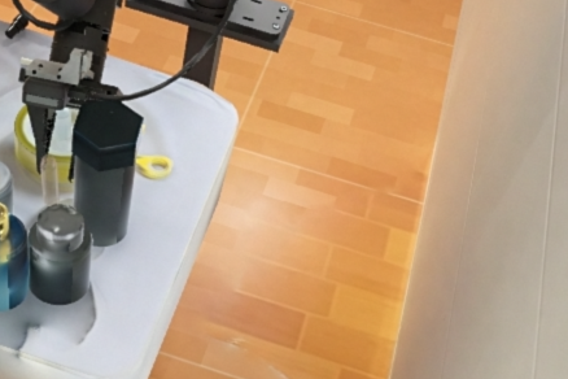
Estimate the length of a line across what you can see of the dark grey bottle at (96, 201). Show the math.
Physical size ~ 5.9 cm
Edges: (72, 200), (130, 204)
Size in pixels = sqrt((130 - 72)**2 + (204 - 200)**2) = 58 px
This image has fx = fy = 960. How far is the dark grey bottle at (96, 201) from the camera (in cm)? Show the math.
Depth = focal length * physical size / size in pixels = 960 * 5.9 / 58 = 97.7 cm
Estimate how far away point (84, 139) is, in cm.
89.9
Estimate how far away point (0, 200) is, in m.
0.96
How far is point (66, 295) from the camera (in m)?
0.95
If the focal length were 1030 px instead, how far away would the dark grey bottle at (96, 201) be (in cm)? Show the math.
Depth = focal length * physical size / size in pixels = 1030 * 5.9 / 58 = 104.8 cm
